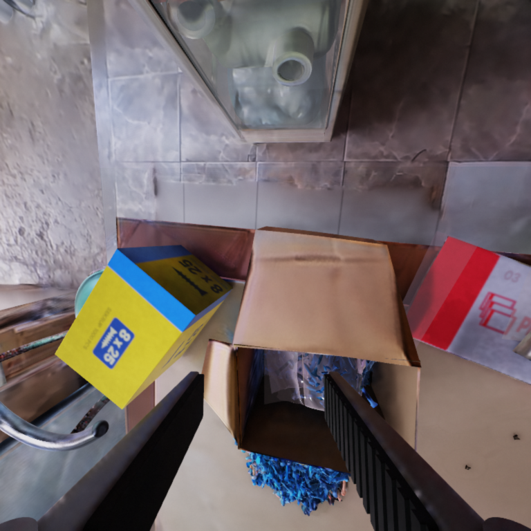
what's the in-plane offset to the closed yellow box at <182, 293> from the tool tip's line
The offset is 78 mm left and 45 mm up.
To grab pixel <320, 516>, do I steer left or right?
Right, no doubt.
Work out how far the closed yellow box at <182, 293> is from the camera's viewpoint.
It's 189 mm away.
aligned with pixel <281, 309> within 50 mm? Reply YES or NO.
YES
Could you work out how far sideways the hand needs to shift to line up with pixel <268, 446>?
I'd say 4 mm right.
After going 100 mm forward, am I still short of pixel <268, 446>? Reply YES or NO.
NO
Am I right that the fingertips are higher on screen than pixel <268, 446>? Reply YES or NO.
YES.
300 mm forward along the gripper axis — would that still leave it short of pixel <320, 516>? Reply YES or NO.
NO
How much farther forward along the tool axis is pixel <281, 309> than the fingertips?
Pixel <281, 309> is 74 mm ahead.
